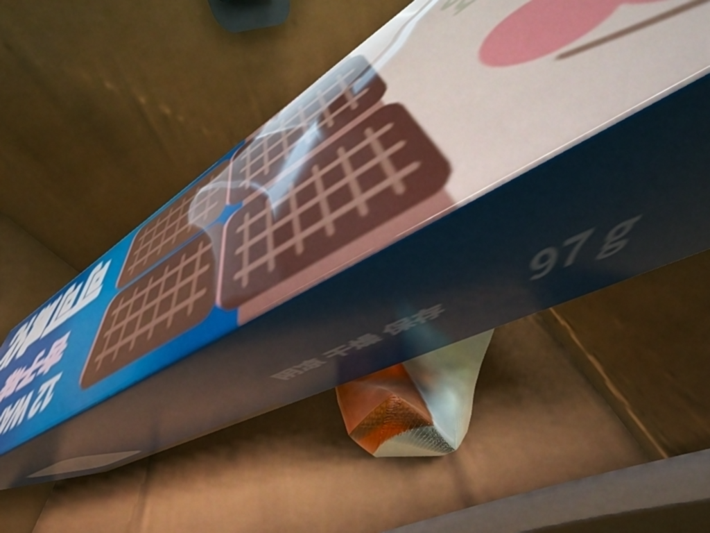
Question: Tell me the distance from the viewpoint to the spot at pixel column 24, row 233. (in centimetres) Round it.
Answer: approximately 11 centimetres

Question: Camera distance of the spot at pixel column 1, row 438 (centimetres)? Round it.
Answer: approximately 6 centimetres

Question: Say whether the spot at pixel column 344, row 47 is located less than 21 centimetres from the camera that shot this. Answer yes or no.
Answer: yes

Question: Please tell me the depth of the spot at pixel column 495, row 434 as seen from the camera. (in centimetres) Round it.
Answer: approximately 10 centimetres

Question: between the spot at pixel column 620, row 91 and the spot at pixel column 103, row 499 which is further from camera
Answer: the spot at pixel column 103, row 499

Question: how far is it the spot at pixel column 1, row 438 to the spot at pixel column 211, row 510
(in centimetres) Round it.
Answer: approximately 7 centimetres

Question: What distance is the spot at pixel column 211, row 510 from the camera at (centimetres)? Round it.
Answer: approximately 10 centimetres

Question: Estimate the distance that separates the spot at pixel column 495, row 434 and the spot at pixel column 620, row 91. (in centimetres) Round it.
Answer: approximately 11 centimetres

